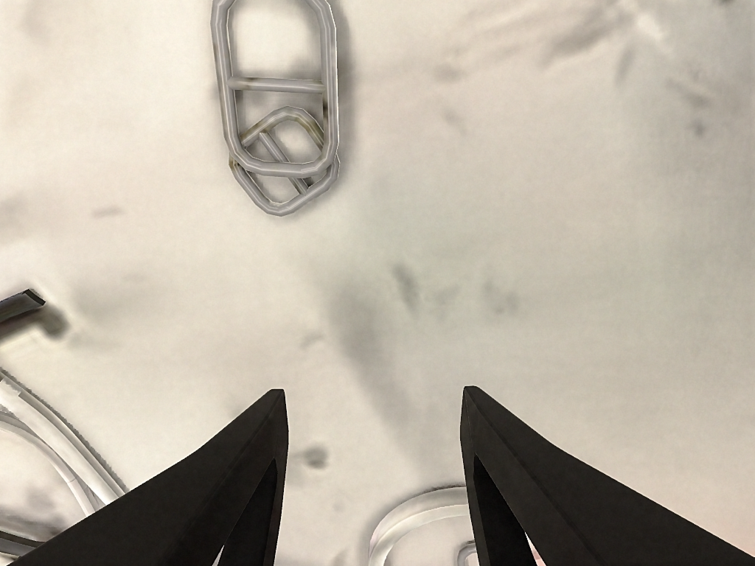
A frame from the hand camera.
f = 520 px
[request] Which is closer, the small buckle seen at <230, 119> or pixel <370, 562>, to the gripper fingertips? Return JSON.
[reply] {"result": "small buckle seen at <230, 119>"}
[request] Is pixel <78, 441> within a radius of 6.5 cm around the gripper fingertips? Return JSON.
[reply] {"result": false}
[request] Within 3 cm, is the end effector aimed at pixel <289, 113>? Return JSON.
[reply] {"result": false}
